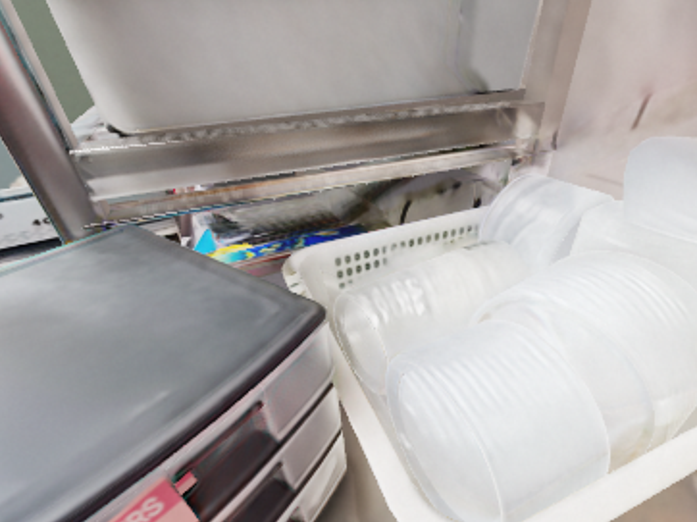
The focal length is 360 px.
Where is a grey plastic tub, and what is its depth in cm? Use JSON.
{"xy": [129, 26], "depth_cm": 26.4}
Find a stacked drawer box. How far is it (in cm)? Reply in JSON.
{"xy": [170, 478], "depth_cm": 13.9}
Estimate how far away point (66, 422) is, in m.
0.145
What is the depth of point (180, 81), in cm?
29.3
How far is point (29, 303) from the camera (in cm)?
21.7
